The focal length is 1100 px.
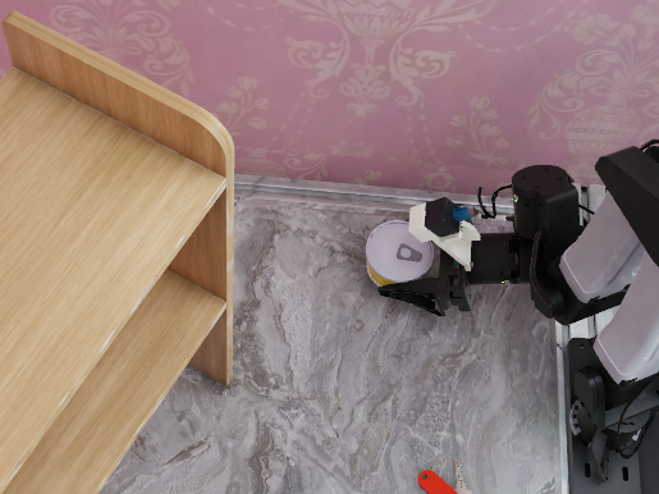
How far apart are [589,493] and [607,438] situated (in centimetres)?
6.2

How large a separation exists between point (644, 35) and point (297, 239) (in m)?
0.440

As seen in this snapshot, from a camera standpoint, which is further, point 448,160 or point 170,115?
point 448,160

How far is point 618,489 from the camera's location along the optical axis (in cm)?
116.9

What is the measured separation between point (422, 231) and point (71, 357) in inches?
19.18

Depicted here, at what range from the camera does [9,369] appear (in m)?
0.746

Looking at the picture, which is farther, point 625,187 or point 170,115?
point 625,187

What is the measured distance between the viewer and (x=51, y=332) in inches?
30.01

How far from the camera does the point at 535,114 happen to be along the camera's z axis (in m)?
1.262

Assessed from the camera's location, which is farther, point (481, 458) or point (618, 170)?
point (481, 458)

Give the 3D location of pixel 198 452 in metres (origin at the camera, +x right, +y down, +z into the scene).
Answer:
(-0.140, 0.220, 1.163)

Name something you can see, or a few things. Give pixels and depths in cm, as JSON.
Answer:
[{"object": "red key tag", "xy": [442, 488], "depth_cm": 116.2}, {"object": "yellow can", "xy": [404, 262], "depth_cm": 121.7}]

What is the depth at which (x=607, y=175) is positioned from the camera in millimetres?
939

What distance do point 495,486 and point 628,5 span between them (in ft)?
1.669

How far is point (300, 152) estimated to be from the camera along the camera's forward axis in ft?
4.431

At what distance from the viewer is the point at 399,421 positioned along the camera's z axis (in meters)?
1.200

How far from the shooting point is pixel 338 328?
4.097ft

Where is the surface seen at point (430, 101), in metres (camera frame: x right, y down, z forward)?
(0.113, -0.163, 1.251)
